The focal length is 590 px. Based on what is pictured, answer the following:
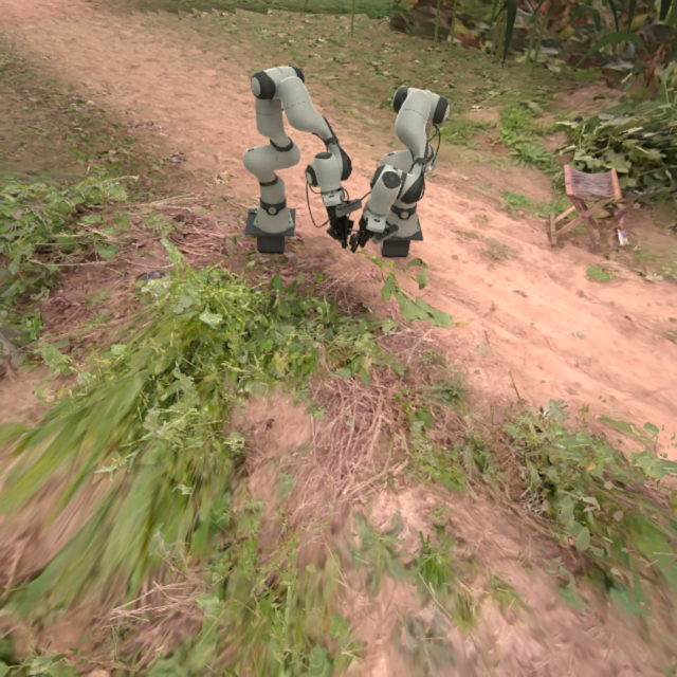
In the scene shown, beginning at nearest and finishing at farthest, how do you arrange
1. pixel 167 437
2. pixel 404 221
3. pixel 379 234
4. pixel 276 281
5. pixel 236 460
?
pixel 167 437 → pixel 236 460 → pixel 379 234 → pixel 276 281 → pixel 404 221

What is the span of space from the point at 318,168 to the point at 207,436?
1044mm

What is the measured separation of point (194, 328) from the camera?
82.37 inches

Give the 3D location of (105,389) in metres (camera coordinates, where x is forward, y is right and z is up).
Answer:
(1.980, -0.781, -0.172)

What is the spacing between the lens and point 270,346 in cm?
211.1

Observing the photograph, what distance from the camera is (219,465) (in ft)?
6.35

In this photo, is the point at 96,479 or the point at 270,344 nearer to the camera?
the point at 96,479

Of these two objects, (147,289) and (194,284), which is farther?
(147,289)

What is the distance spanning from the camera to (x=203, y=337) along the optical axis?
2.09 metres

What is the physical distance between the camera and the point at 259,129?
8.012 feet

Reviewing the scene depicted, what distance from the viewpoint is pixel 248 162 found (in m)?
2.48

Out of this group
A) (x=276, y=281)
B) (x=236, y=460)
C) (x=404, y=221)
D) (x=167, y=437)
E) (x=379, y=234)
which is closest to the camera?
(x=167, y=437)

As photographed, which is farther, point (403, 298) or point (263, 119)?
point (263, 119)

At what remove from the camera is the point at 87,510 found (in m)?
1.83

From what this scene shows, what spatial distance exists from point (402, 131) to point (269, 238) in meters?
0.91

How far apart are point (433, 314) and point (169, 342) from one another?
3.155 feet

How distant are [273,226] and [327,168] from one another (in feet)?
1.96

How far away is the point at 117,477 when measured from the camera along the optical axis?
1850 millimetres

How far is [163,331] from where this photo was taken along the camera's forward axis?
2.10m

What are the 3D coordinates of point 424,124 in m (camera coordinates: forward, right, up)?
(2.144, 0.313, 0.776)

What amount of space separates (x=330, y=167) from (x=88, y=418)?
1.21 metres

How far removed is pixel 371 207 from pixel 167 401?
3.156 feet

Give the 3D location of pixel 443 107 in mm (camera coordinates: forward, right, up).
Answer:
(2221, 395, 868)
